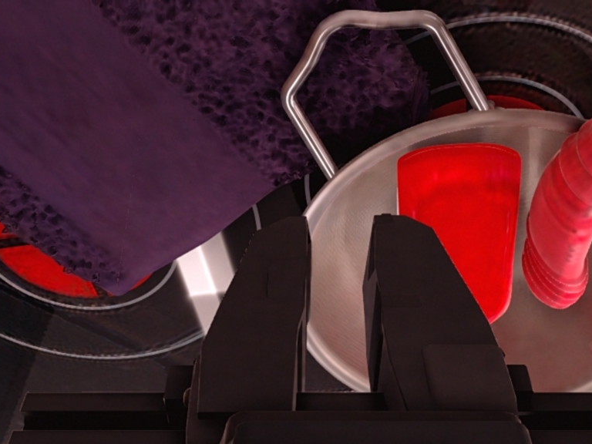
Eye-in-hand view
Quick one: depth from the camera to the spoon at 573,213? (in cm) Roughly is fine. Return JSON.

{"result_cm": 14}

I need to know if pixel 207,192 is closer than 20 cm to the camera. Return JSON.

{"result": true}

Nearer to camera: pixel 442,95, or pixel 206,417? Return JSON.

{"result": "pixel 206,417"}

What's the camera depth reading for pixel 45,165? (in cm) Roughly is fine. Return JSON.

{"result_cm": 16}

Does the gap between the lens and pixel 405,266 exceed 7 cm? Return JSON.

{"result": true}

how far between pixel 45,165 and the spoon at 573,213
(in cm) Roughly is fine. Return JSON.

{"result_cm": 12}

